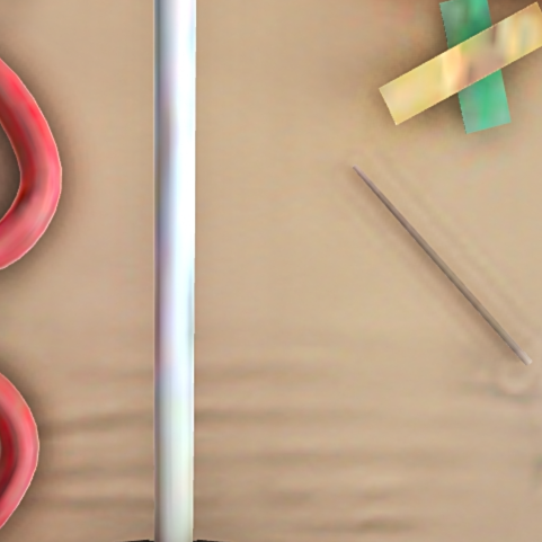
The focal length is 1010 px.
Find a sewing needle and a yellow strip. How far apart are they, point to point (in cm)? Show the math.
Sewing needle: at (505, 337), depth ≈ 15.8 cm
Yellow strip: at (452, 63), depth ≈ 14.8 cm
Offset in the image plane ≈ 4.2 cm
Depth offset = 15.8 - 14.8 = 1.0 cm
Straight-line distance = sqrt(offset in the image plane^2 + depth offset^2) = sqrt(4.2^2 + 1.0^2) = 4.3 cm
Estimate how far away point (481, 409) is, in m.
0.161
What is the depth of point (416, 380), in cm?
16.1
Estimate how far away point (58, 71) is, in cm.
15.2
